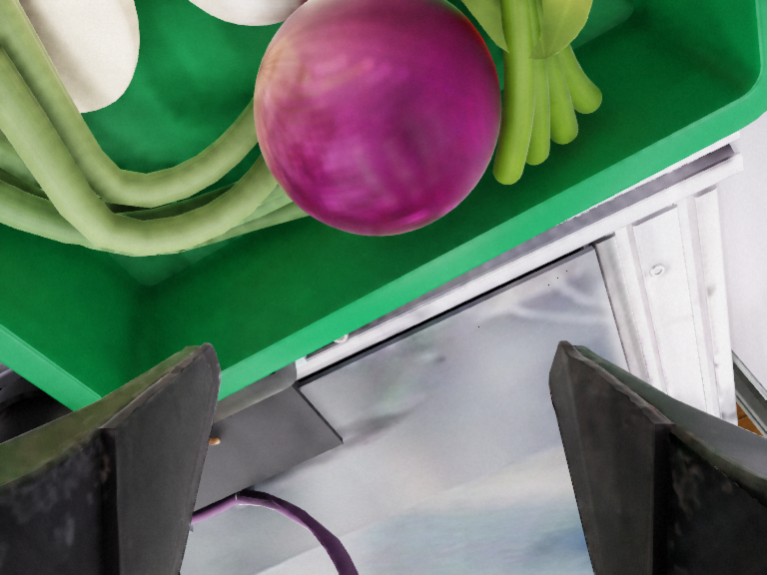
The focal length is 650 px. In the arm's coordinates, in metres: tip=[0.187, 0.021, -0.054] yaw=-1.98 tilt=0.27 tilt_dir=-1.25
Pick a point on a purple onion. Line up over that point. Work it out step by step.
Purple onion: at (367, 89)
Where the gripper would land: (352, 225)
Error right in the picture ~ 0.005 m
Error up in the picture ~ 0.038 m
Picture right, in the arm's axes = (cos(yaw), sin(yaw)) = (cos(-1.98), sin(-1.98)) = (-0.398, -0.917)
Picture up, in the arm's axes = (-sin(yaw), cos(yaw)) = (0.917, -0.398)
Move = error right * picture right + error up * picture up = 0.005 * (-0.398, -0.917) + 0.038 * (0.917, -0.398) = (0.033, -0.020) m
Target = tip + move = (0.187, 0.021) + (0.033, -0.020) = (0.220, 0.001) m
Length of the move = sqrt(0.033**2 + (-0.020)**2) = 0.039 m
Lined up before the move (within 0.02 m)? 0.039 >= 0.02, so no
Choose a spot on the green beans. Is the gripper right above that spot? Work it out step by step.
Green beans: at (87, 170)
Where the gripper would land: (352, 225)
Error right in the picture ~ -0.067 m
Error up in the picture ~ 0.011 m
Picture right, in the arm's axes = (cos(yaw), sin(yaw)) = (cos(-1.98), sin(-1.98)) = (-0.398, -0.917)
Picture up, in the arm's axes = (-sin(yaw), cos(yaw)) = (0.917, -0.398)
Move = error right * picture right + error up * picture up = -0.067 * (-0.398, -0.917) + 0.011 * (0.917, -0.398) = (0.037, 0.057) m
Target = tip + move = (0.187, 0.021) + (0.037, 0.057) = (0.224, 0.078) m
Length of the move = sqrt(0.037**2 + 0.057**2) = 0.068 m
Lined up (within 0.02 m)? 0.068 >= 0.02, so no
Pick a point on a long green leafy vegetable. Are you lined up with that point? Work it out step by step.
Long green leafy vegetable: at (534, 28)
Where the gripper would land: (352, 225)
Error right in the picture ~ 0.049 m
Error up in the picture ~ 0.044 m
Picture right, in the arm's axes = (cos(yaw), sin(yaw)) = (cos(-1.98), sin(-1.98)) = (-0.398, -0.917)
Picture up, in the arm's axes = (-sin(yaw), cos(yaw)) = (0.917, -0.398)
Move = error right * picture right + error up * picture up = 0.049 * (-0.398, -0.917) + 0.044 * (0.917, -0.398) = (0.021, -0.062) m
Target = tip + move = (0.187, 0.021) + (0.021, -0.062) = (0.208, -0.041) m
Length of the move = sqrt(0.021**2 + (-0.062)**2) = 0.065 m
Lined up (within 0.02 m)? 0.065 >= 0.02, so no
